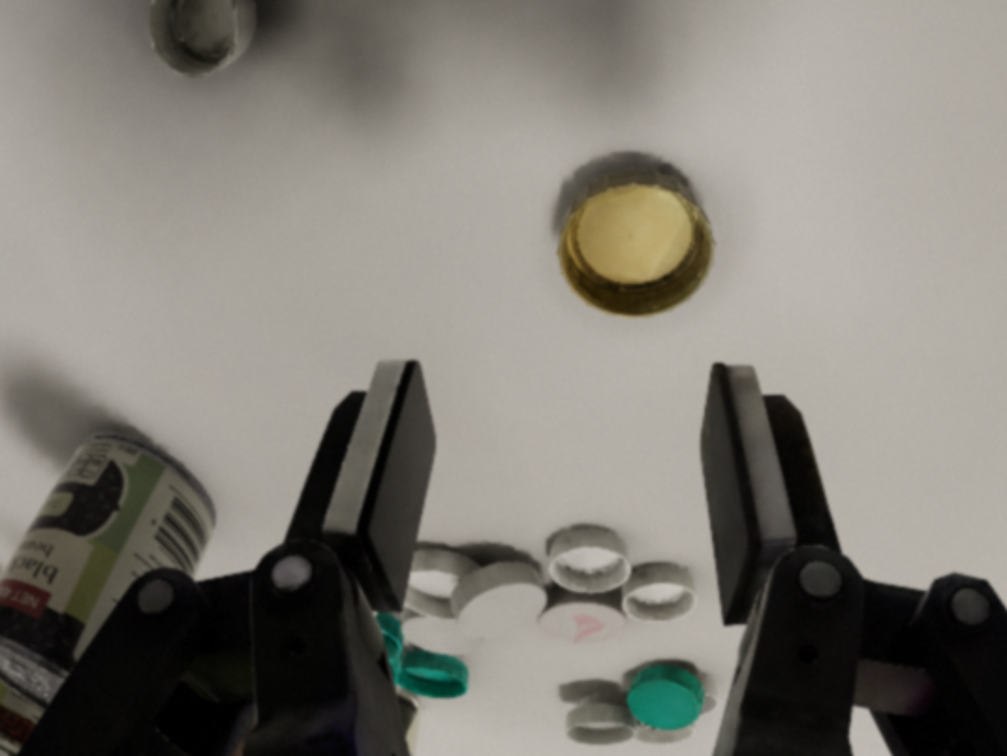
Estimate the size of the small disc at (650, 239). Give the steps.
Physical size ≈ 4.0 cm
Endpoints: (559, 262), (709, 225)
Size in pixels = √((709 - 559)² + (262 - 225)²) = 154 px
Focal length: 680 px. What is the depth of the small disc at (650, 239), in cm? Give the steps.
Depth = focal length · physical size / size in pixels = 680 · 4.0 / 154 = 17.7 cm
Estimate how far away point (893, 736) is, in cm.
7.4
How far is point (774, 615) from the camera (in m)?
0.07
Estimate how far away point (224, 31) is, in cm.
14.8
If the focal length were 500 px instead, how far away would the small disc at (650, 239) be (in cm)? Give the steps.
Depth = focal length · physical size / size in pixels = 500 · 4.0 / 154 = 13.0 cm
